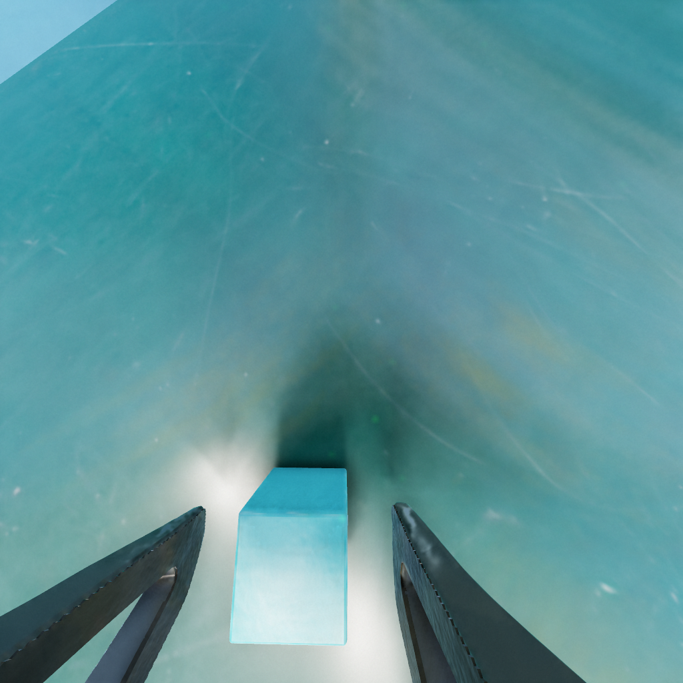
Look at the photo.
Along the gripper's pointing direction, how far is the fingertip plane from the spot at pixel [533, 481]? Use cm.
around 1.4 cm
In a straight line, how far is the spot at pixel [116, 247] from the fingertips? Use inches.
around 5.7 in
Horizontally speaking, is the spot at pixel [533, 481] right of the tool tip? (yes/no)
yes
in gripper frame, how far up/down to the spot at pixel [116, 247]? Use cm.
10.2 cm up
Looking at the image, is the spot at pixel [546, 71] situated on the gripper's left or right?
right
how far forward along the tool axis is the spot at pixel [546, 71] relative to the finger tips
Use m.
around 0.065 m
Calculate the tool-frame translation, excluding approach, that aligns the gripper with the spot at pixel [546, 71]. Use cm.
12.7 cm right and 20.2 cm up
